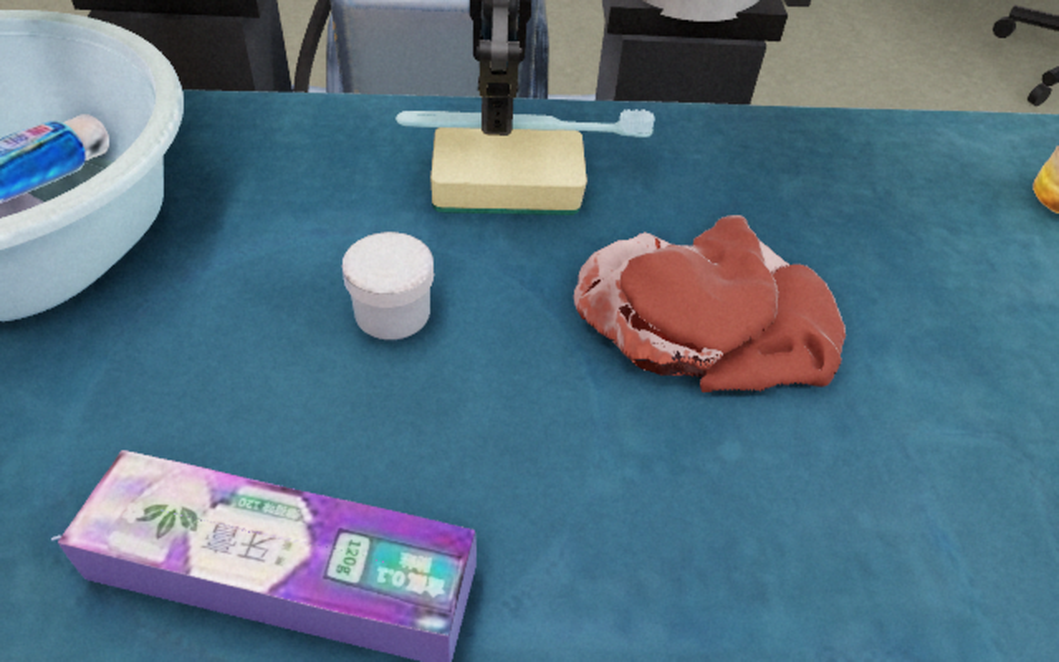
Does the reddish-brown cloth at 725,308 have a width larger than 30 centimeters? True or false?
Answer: False
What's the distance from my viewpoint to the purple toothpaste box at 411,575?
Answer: 39.0 centimeters
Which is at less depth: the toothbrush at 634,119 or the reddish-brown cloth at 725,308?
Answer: The reddish-brown cloth
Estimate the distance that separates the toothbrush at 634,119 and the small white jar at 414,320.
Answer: 22.0 centimeters
